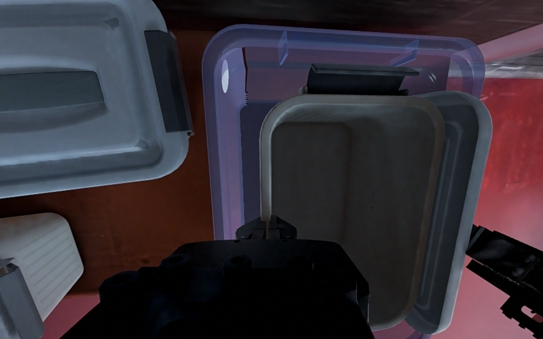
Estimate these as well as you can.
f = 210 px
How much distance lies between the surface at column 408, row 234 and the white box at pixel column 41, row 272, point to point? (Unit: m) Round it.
0.45 metres
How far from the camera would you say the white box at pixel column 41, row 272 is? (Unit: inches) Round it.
11 inches
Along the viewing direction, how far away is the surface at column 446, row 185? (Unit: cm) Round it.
18 centimetres
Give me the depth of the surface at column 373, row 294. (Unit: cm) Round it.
25 centimetres
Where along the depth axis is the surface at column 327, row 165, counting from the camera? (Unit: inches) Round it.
12 inches
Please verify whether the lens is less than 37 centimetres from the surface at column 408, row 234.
Yes
